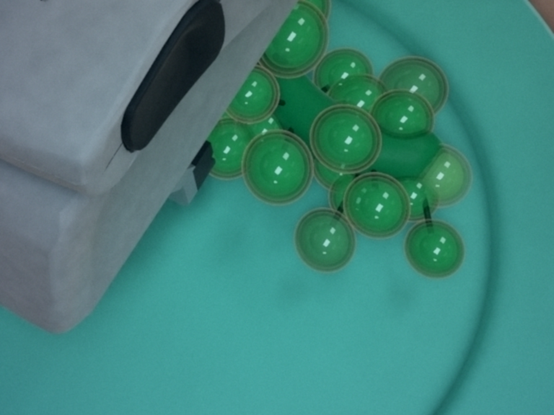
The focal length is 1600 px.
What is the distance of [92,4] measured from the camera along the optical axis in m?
0.289

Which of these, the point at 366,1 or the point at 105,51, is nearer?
the point at 105,51

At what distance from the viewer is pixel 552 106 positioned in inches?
17.89

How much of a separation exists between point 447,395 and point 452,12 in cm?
11.3

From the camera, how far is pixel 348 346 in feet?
1.444

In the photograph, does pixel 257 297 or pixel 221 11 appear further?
pixel 257 297

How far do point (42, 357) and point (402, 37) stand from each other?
0.458ft

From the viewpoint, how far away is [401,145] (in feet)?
1.413

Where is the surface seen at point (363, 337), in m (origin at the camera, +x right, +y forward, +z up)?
(0.024, 0.441, -0.036)

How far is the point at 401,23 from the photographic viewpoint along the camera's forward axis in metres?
0.469

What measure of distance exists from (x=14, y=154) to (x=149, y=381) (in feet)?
0.511

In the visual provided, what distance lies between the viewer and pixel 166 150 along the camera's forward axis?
365 mm

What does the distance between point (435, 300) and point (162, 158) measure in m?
0.112

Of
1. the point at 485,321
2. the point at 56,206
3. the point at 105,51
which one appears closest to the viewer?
the point at 105,51

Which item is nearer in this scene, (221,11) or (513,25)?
(221,11)

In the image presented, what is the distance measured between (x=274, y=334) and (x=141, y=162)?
10.3 cm

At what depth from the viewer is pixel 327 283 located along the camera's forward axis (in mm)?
447

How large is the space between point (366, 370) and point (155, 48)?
173 millimetres

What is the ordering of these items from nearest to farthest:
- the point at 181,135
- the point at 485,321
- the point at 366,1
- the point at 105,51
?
the point at 105,51, the point at 181,135, the point at 485,321, the point at 366,1

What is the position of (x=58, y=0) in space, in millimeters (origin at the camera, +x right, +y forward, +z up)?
(-40, 291, 38)

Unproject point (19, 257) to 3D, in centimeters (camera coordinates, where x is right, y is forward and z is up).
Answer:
(-5.3, 33.1, -1.0)

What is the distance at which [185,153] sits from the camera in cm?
37.7

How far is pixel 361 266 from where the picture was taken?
0.448 meters
